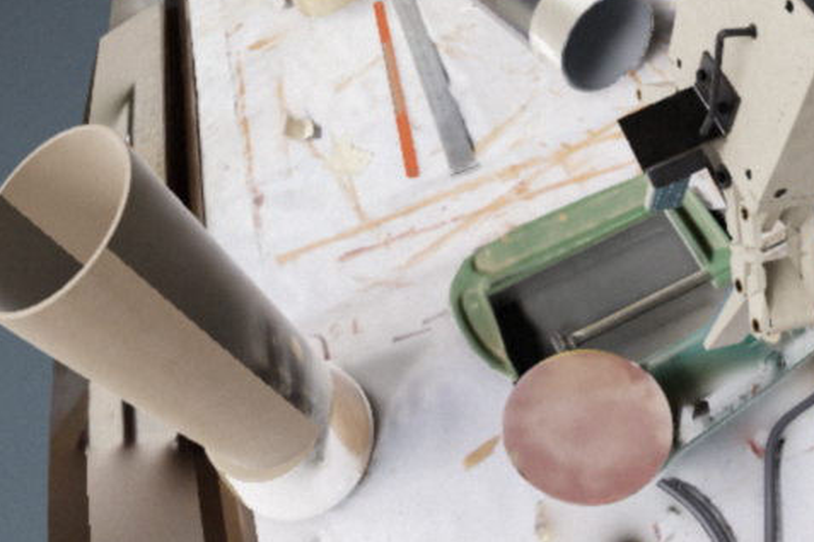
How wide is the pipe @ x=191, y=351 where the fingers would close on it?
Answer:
~9.6cm
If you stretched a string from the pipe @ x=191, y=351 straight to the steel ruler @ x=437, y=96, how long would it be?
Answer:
~43.4cm
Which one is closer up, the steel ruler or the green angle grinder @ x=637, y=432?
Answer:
The green angle grinder
